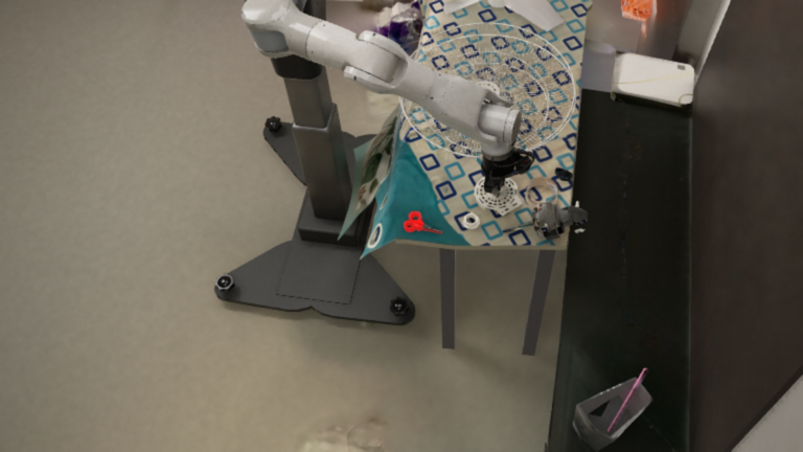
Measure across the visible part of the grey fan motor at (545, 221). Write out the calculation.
Actual size ≈ 9.0 cm
Edge pixels: (545, 202), (545, 239)
Size in the image = 239 - 202 = 37 px
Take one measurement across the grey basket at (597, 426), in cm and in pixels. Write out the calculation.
Actual size ≈ 18.9 cm
Edge pixels: (577, 434), (648, 391)
Size in the image = sqrt((648 - 577)^2 + (434 - 391)^2) = 83 px
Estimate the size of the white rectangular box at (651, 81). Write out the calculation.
Actual size ≈ 23.0 cm
Edge pixels: (612, 75), (692, 89)
Size in the image = sqrt((692 - 612)^2 + (89 - 75)^2) = 81 px
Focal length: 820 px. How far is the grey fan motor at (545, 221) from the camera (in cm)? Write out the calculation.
Depth = focal length * actual size / size in the image = 820 * 9.0 / 37 = 199.5 cm
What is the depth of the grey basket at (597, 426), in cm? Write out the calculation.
Depth = focal length * actual size / size in the image = 820 * 18.9 / 83 = 186.7 cm
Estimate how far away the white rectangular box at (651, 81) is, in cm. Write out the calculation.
Depth = focal length * actual size / size in the image = 820 * 23.0 / 81 = 232.8 cm
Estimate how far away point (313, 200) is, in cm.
275.9
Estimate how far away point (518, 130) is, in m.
1.855
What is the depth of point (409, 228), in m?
2.058
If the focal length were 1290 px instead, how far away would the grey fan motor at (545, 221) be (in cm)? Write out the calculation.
Depth = focal length * actual size / size in the image = 1290 * 9.0 / 37 = 313.8 cm
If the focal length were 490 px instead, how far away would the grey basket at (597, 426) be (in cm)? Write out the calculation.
Depth = focal length * actual size / size in the image = 490 * 18.9 / 83 = 111.6 cm
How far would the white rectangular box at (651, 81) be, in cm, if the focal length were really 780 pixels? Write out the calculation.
Depth = focal length * actual size / size in the image = 780 * 23.0 / 81 = 221.5 cm
